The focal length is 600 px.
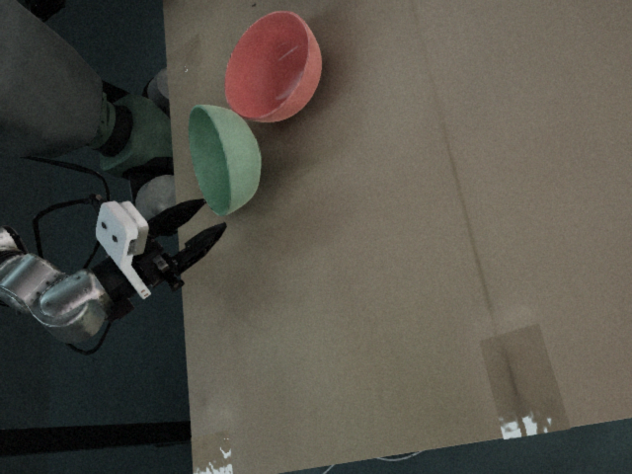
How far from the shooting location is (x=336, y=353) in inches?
24.41

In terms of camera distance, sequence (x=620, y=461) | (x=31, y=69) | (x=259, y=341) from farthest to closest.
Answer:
(x=620, y=461)
(x=31, y=69)
(x=259, y=341)

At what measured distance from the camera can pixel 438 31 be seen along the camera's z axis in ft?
2.049

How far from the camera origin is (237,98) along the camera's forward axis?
0.735 metres

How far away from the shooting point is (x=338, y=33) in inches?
28.02

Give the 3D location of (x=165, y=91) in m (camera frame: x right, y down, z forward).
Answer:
(-0.279, -0.270, 1.104)

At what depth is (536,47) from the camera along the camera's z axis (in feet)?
1.819

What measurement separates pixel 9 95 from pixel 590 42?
70.6cm

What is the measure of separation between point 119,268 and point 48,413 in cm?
200.6

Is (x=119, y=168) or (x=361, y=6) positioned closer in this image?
(x=361, y=6)

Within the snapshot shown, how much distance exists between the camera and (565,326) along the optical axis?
489 millimetres

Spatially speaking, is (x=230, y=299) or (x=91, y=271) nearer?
(x=91, y=271)

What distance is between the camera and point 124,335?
6.885 ft

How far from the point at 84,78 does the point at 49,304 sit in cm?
48.1

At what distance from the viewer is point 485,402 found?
516 millimetres

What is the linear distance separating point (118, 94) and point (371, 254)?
1.358 metres

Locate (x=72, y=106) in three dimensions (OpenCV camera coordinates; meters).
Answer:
(-0.365, -0.196, 0.894)
